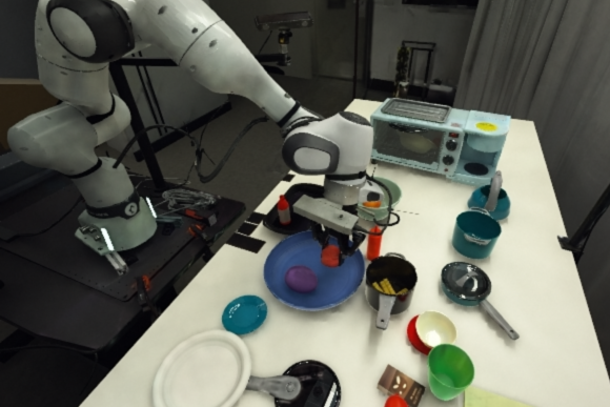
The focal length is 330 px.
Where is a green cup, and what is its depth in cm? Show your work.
Position in the image: (459, 368)
Edges: (428, 372), (474, 372)
Span in the image = 474 - 428 = 46 px
Actual span ≈ 8.3 cm
Depth = focal length · actual span / span in the image = 330 · 8.3 / 46 = 59.5 cm
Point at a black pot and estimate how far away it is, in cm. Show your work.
Position in the image: (401, 277)
Edges: (366, 291), (414, 291)
Span in the image = 414 - 366 = 48 px
Actual span ≈ 10.6 cm
Depth = focal length · actual span / span in the image = 330 · 10.6 / 48 = 72.9 cm
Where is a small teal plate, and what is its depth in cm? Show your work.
Position in the image: (255, 312)
Edges: (222, 314), (266, 314)
Span in the image = 266 - 222 = 44 px
Actual span ≈ 9.9 cm
Depth = focal length · actual span / span in the image = 330 · 9.9 / 44 = 74.2 cm
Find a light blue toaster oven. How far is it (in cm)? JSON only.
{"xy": [399, 142], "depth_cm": 115.6}
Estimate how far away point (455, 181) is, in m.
1.152
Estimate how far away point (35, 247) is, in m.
0.942
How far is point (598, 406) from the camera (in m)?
0.583
